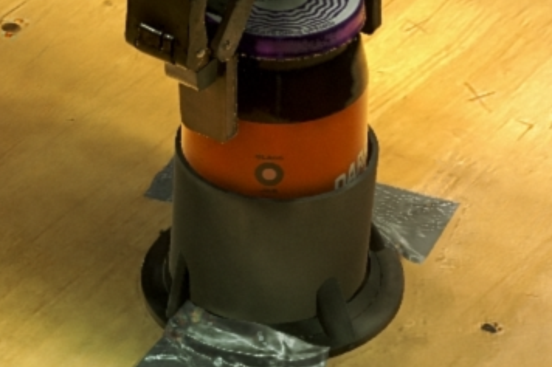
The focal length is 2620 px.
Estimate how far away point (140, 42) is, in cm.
92.0
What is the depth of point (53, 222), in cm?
108.8
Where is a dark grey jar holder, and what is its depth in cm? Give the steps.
Position in the image: (227, 319)
Edges: (145, 254), (404, 281)
Size in the image = √((404 − 145)² + (281 − 254)²) = 260 px
Actual size ≈ 10.5 cm
Distance = focal length × actual size / size in the image = 2620 × 10.5 / 260 = 105.8 cm
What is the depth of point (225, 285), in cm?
101.1
